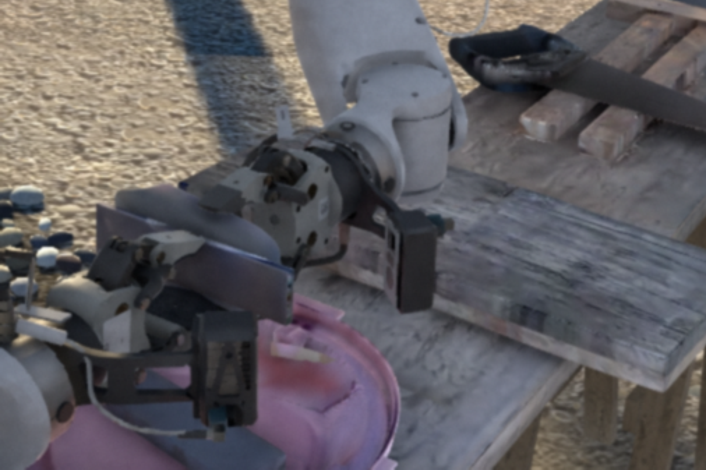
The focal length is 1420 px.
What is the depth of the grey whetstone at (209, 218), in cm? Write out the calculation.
Real span ≈ 11.0 cm
Edges: (126, 189), (274, 242)
Apparent span = √((274 − 126)² + (242 − 189)²) = 157 px
Distance = focal length × real span / apparent span = 1420 × 11.0 / 157 = 99.5 cm
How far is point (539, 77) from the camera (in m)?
1.613
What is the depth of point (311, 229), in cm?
103.2
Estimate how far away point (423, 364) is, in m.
1.138
